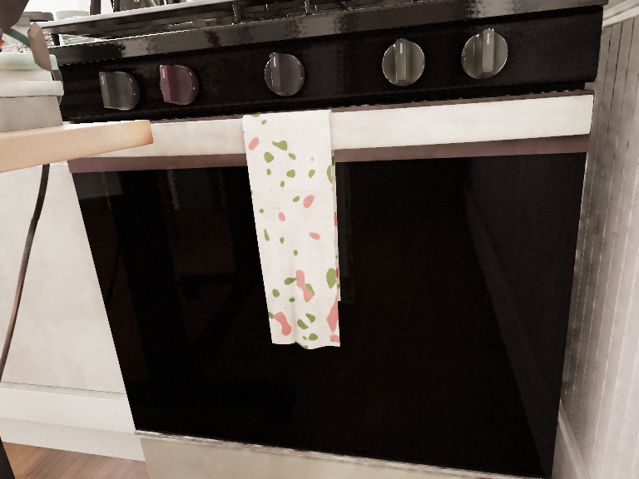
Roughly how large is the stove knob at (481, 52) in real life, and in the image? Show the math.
True size ≈ 5.1 cm
Endpoints: (468, 39), (499, 70)
Size in the image = sqrt((499 - 468)^2 + (70 - 39)^2) = 44 px
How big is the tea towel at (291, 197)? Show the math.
True size ≈ 32.4 cm
Endpoints: (286, 112), (302, 346)
Size in the image = sqrt((302 - 286)^2 + (346 - 112)^2) = 235 px
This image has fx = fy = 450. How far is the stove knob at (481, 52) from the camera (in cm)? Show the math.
Depth = focal length * true size / size in the image = 450 * 5.1 / 44 = 52.2 cm
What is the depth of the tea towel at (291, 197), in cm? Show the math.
Depth = focal length * true size / size in the image = 450 * 32.4 / 235 = 62.0 cm
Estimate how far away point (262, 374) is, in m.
0.776
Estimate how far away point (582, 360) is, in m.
0.804
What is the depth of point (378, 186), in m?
0.624
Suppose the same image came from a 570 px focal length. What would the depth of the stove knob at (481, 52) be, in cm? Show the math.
Depth = focal length * true size / size in the image = 570 * 5.1 / 44 = 66.1 cm
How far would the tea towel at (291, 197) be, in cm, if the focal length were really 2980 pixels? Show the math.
Depth = focal length * true size / size in the image = 2980 * 32.4 / 235 = 410.9 cm
